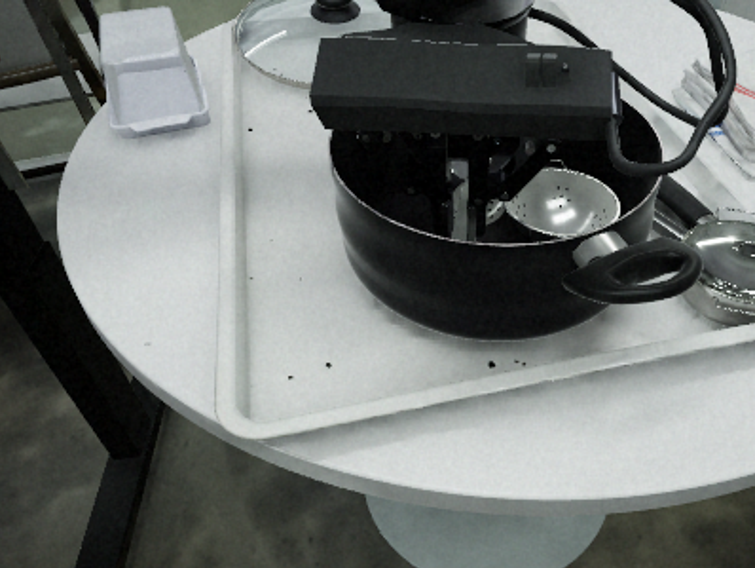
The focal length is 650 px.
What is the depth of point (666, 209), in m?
0.596
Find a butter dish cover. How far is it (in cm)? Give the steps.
Location: (165, 67)
Opposite edges: (104, 74), (187, 53)
Size in pixels = √((187 - 104)² + (74 - 53)²) = 86 px
True size ≈ 8.4 cm
Distance from the camera = focal length × true size / size in pixels = 650 × 8.4 / 86 = 63.5 cm
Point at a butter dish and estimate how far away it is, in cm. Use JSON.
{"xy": [143, 126], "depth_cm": 66.0}
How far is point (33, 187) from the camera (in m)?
1.827
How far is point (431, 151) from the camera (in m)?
0.404
